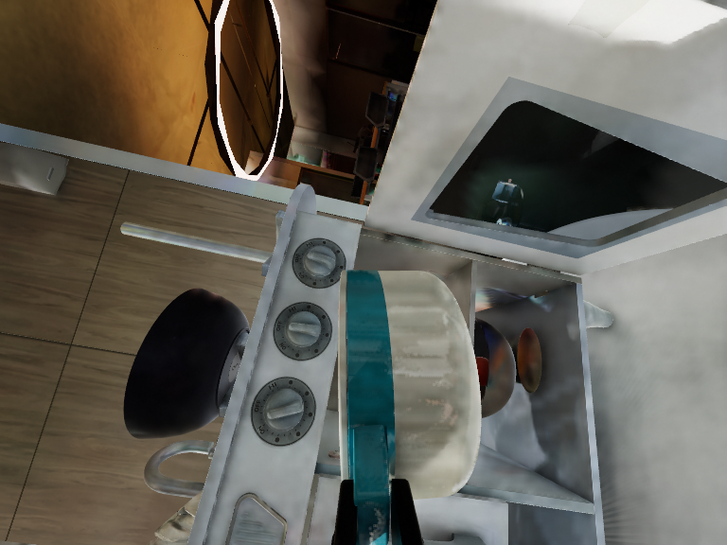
Operator: Quick one: depth of the black wok at <193, 331>?
Robot: 278 mm or so.
Operator: I'm trying to figure out if the spot at pixel <117, 268> or the white pot at <420, 434> is closer to the camera. Which?
Robot: I'd say the white pot at <420, 434>.
Operator: For the spot at pixel <417, 377> and the spot at pixel <489, 420>, whose distance to the camera is larger?
Robot: The spot at pixel <489, 420> is the farther one.
Operator: From this vantage point, how far off is the spot at pixel <462, 320>?
Robot: Estimated at 126 mm.
Operator: Say the depth of the spot at pixel <118, 411>.
Robot: Its depth is about 1449 mm.
Operator: The spot at pixel <270, 290> is how far from the camera?
Robot: The spot at pixel <270, 290> sits about 283 mm away.
